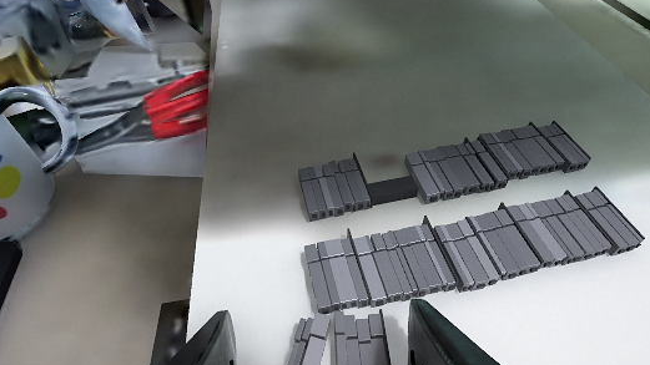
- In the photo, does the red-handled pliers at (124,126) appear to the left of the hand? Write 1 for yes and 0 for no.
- 1
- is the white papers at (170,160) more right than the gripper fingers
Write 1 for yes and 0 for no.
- 0
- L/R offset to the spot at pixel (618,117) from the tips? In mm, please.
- To line the gripper up with the spot at pixel (618,117), it needs to move 140 mm right.
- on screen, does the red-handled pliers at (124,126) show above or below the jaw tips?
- In the image, the red-handled pliers at (124,126) is above the jaw tips.
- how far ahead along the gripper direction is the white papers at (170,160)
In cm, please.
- For the fingertips to be even with the white papers at (170,160), the arm must advance 22.7 cm.
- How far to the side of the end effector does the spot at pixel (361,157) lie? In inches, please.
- The left/right displacement of the spot at pixel (361,157) relative to the tool tip is 0.8 in right.
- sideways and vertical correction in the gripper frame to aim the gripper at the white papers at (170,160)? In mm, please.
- To line the gripper up with the white papers at (170,160) in its own frame, it should move 115 mm left and 45 mm down.
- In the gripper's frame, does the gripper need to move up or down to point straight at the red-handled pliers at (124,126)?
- To aim directly at the red-handled pliers at (124,126), the end effector must shift, in its own frame, down.
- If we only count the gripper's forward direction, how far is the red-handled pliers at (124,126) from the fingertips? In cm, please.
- The fingertips would draw even with the red-handled pliers at (124,126) after a forward move of 26.4 cm.
